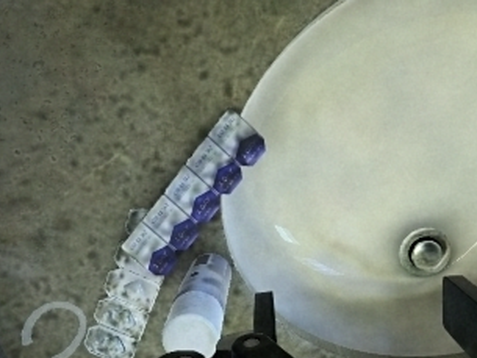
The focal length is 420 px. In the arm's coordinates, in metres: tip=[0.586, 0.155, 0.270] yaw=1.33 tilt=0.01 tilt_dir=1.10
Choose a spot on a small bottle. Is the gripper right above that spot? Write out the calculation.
Small bottle: pixel (204, 272)
Going straight down, the gripper lands at: (291, 188)
Offset right in the picture ≈ -0.081 m
Offset up in the picture ≈ -0.030 m
Picture right, in the arm's axes = (cos(yaw), sin(yaw)) = (cos(1.33), sin(1.33)) = (0.238, 0.971)
Picture up, in the arm's axes = (-sin(yaw), cos(yaw)) = (-0.971, 0.238)
Move = offset right · picture right + offset up · picture up = -0.081 · (0.238, 0.971) + (-0.030) · (-0.971, 0.238) = (0.010, -0.086) m
New position = tip + move = (0.586, 0.155) + (0.010, -0.086) = (0.596, 0.069) m
Distance to move = √(0.010² + (-0.086)²) = 0.087 m
Lined up (within 0.02 m)? 0.087 ≥ 0.02, so no
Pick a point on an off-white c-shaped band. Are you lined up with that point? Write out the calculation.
Off-white c-shaped band: pixel (83, 324)
Going straight down, the gripper lands at: (291, 188)
Offset right in the picture ≈ -0.200 m
Offset up in the picture ≈ -0.083 m
Picture right, in the arm's axes = (cos(yaw), sin(yaw)) = (cos(1.33), sin(1.33)) = (0.238, 0.971)
Picture up, in the arm's axes = (-sin(yaw), cos(yaw)) = (-0.971, 0.238)
Move = offset right · picture right + offset up · picture up = -0.200 · (0.238, 0.971) + (-0.083) · (-0.971, 0.238) = (0.033, -0.214) m
New position = tip + move = (0.586, 0.155) + (0.033, -0.214) = (0.619, -0.059) m
Distance to move = √(0.033² + (-0.214)²) = 0.217 m
Lined up (within 0.02 m)? 0.217 ≥ 0.02, so no
